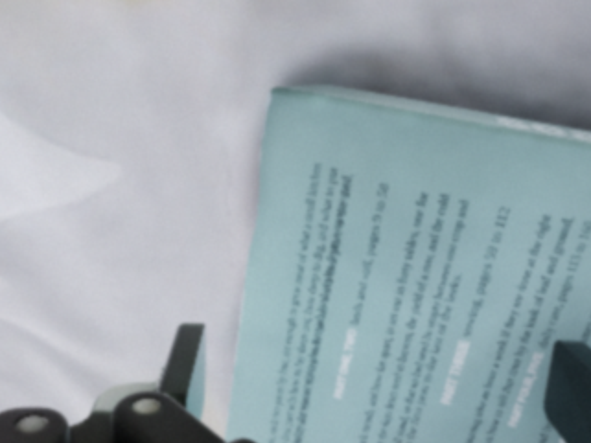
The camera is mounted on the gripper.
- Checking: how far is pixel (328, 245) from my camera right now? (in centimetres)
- Approx. 18.6 cm.
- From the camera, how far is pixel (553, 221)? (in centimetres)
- Approx. 17.1 cm.
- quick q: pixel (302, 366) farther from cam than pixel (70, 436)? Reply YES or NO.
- YES.
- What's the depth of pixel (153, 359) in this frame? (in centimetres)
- Approx. 24.2 cm.
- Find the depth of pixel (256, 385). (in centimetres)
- Approx. 21.0 cm.
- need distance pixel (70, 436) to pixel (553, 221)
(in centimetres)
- Approx. 13.2 cm.
